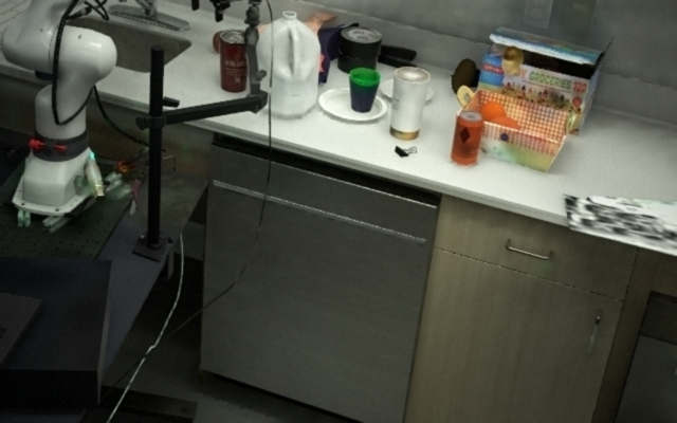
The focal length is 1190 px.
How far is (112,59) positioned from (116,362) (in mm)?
1179

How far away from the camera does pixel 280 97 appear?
9.657ft

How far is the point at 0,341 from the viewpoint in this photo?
2140 mm

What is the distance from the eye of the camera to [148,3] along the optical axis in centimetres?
338.8

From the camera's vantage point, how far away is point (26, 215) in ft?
8.710

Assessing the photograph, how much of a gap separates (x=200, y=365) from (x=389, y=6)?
1.125 meters

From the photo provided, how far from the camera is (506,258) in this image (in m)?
2.825

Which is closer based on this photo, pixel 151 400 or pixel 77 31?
pixel 77 31

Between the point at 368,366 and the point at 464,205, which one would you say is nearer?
the point at 464,205

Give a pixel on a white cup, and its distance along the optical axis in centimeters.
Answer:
(406,123), 291.0 centimeters

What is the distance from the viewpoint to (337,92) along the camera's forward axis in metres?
3.101

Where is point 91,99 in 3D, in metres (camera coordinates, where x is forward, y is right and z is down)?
(3.063, -0.633, -0.286)

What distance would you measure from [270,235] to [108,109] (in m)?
0.528

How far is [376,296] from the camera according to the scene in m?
2.984

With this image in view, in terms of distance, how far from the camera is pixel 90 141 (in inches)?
123.08

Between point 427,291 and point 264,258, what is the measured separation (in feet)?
1.409

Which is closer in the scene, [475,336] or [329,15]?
[475,336]

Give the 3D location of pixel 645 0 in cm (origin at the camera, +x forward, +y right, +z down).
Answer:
(304.8, 78.4, -53.9)

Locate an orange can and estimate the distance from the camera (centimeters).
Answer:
(465, 134), 280.4 centimeters
